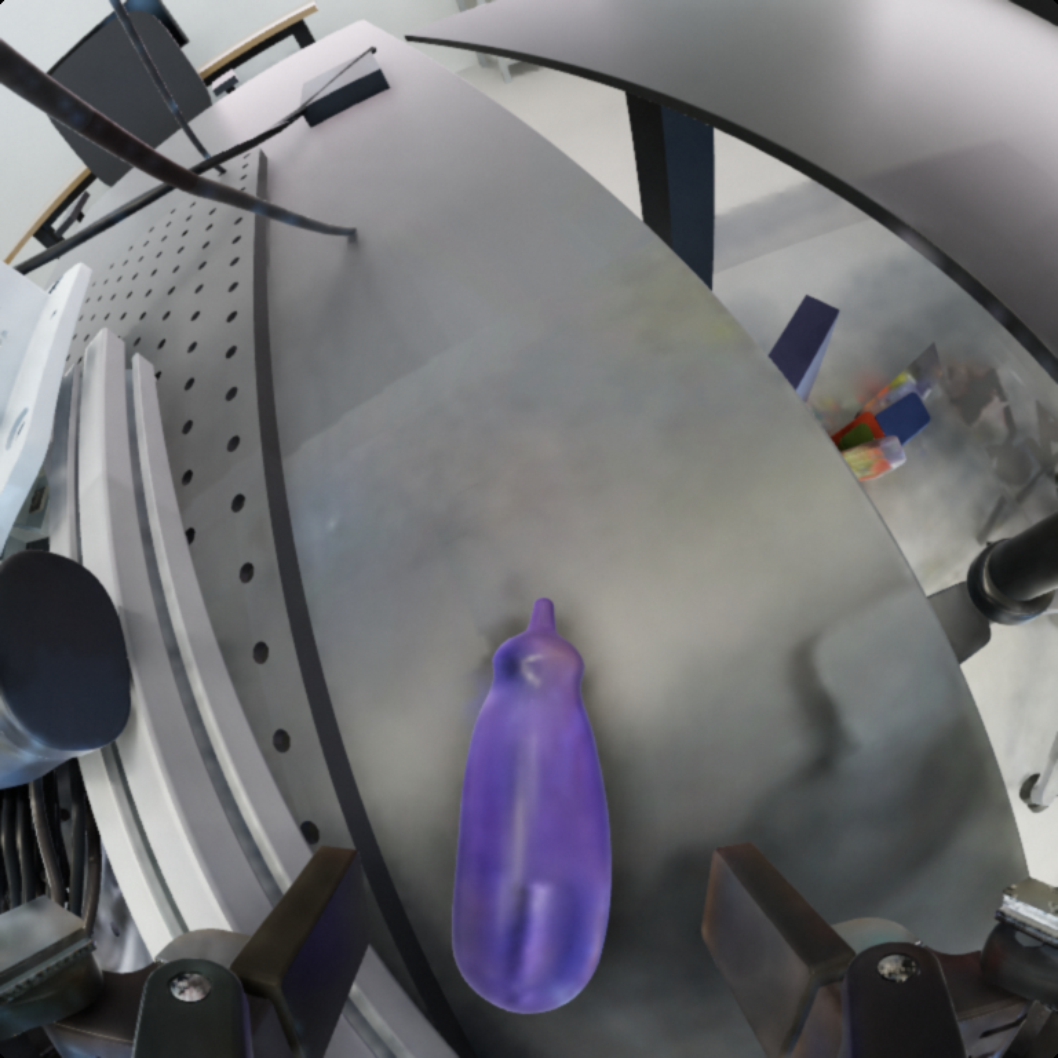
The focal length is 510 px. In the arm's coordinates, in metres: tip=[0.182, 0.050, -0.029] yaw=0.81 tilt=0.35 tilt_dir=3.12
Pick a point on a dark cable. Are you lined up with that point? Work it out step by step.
Dark cable: pixel (40, 830)
Where the gripper would land: (564, 853)
Error right in the picture ≈ -0.145 m
Error up in the picture ≈ -0.020 m, after correcting for the viewing angle (in raw pixels, the point is above the landing spot)
Picture right, in the arm's axes = (cos(yaw), sin(yaw)) = (cos(0.81), sin(0.81)) = (0.689, 0.724)
Picture up, in the arm's axes = (-sin(yaw), cos(yaw)) = (-0.724, 0.689)
Move = error right * picture right + error up * picture up = -0.145 * (0.689, 0.724) + (-0.020) * (-0.724, 0.689) = (-0.085, -0.119) m
Target = tip + move = (0.182, 0.050) + (-0.085, -0.119) = (0.097, -0.069) m
Length of the move = sqrt((-0.085)^2 + (-0.119)^2) = 0.146 m
Lined up (within 0.02 m)? 0.146 >= 0.02, so no
